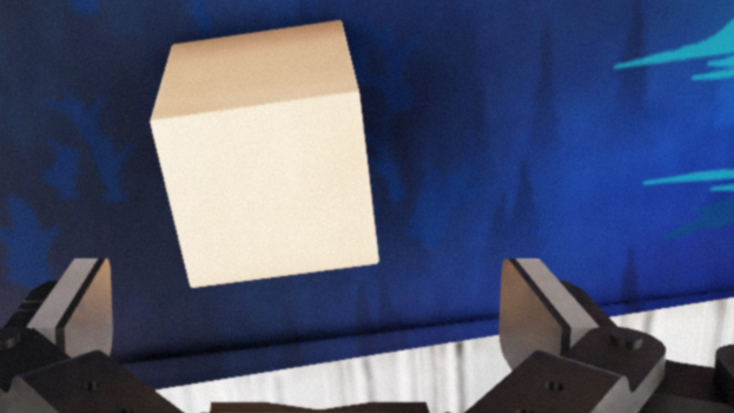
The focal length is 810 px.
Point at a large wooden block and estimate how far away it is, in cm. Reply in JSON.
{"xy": [276, 170], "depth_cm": 23.5}
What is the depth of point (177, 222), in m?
0.243
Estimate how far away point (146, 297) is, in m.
0.329
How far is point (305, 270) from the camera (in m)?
0.251
